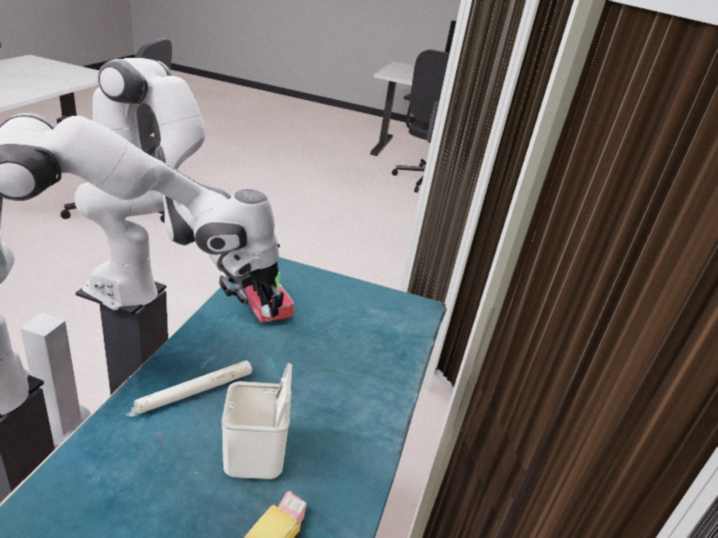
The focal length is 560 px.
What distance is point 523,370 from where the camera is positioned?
1249 mm

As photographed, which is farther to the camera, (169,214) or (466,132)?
(466,132)

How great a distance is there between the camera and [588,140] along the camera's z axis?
3.368 feet

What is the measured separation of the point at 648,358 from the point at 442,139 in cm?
175.6

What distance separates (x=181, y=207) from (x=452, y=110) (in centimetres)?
138.9

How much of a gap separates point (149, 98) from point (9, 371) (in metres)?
0.728

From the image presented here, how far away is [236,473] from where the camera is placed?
1224 millimetres

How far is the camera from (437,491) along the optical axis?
168.0cm

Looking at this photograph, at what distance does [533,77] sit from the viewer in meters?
1.843

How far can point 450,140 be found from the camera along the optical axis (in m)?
2.429

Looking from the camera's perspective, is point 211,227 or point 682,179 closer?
point 682,179

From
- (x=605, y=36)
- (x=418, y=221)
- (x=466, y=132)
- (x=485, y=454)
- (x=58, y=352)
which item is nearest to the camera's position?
(x=605, y=36)

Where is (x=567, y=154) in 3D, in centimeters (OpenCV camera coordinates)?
(40.5, -22.3, 108.7)

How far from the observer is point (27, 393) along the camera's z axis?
4.421 ft

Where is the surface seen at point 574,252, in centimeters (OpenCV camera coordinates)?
(41.8, -3.2, 108.2)

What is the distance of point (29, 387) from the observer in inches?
53.78

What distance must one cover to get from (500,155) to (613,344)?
1.164 m
